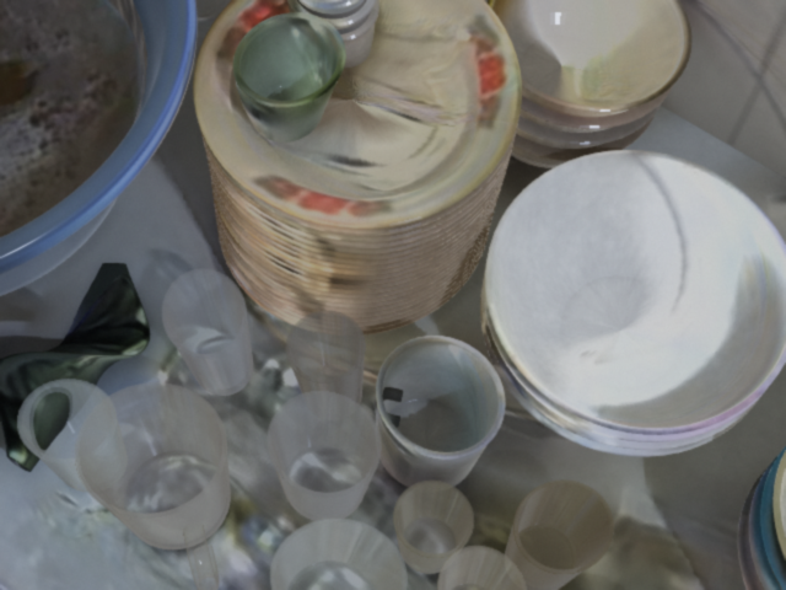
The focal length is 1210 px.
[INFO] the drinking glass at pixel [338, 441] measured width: 67 mm
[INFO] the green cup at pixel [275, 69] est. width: 62 mm
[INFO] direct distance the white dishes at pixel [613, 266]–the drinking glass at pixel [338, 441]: 228 mm
